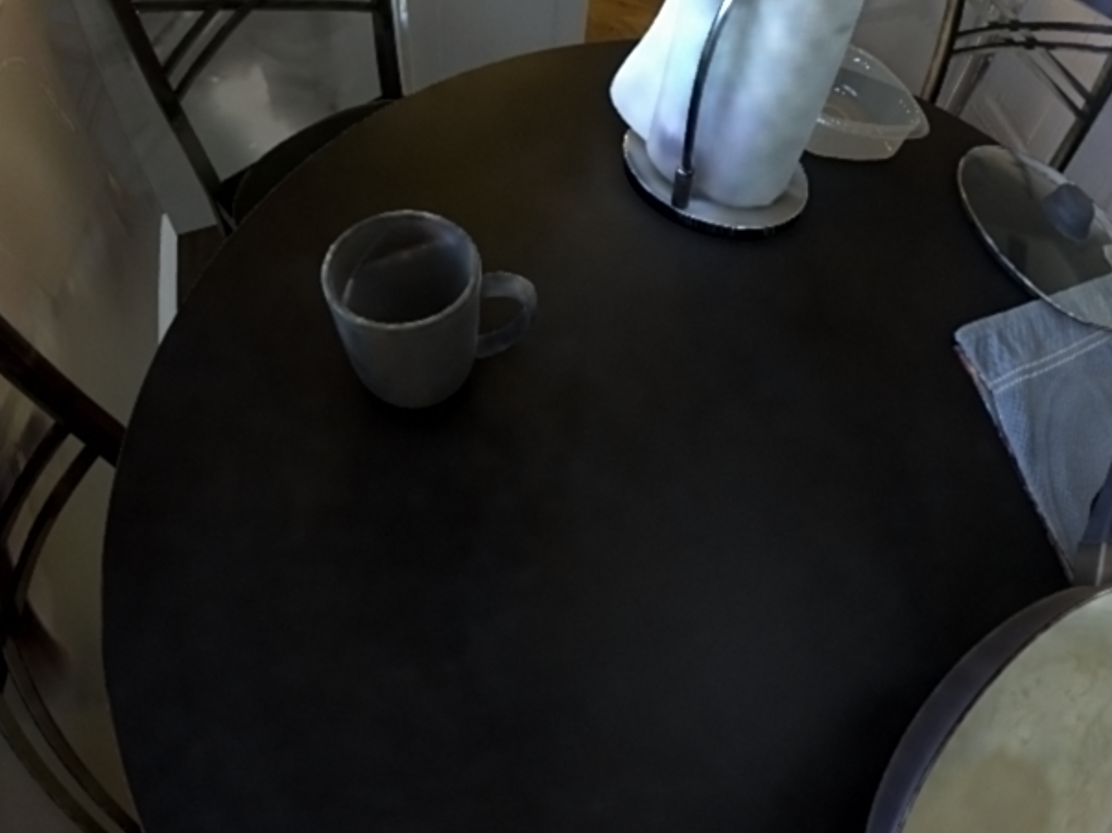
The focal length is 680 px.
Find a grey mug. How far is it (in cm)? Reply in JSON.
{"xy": [402, 286], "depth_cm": 44.4}
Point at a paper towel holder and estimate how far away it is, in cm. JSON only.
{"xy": [668, 198], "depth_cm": 52.7}
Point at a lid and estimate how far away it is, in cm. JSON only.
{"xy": [1029, 212], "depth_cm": 52.0}
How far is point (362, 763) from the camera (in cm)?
32.3
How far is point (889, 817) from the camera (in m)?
0.229
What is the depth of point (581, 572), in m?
0.383
